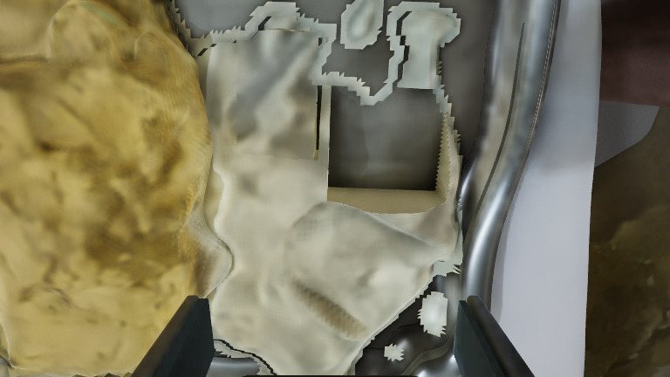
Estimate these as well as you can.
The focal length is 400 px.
Prompt: For this image, determine the depth of the spot at pixel <206, 339>. Give it in centimetres. Digits only.
Response: 12.2

Prompt: How far is the spot at pixel <295, 49> from me, looking through this camera? Give it in centimetres. Digits only.
Response: 21.1

Prompt: So how far away from us is the spot at pixel <599, 69> in this picture? Give it in centimetres. Digits only.
Response: 22.7

Prompt: I need to know which of the spot at pixel <529, 338> and the spot at pixel <379, 305> is farther from the camera.
Response: spot at pixel <529, 338>

Prompt: Need depth of the spot at pixel <341, 13> from the camera. Give it in centimetres. Digits only.
Response: 21.7

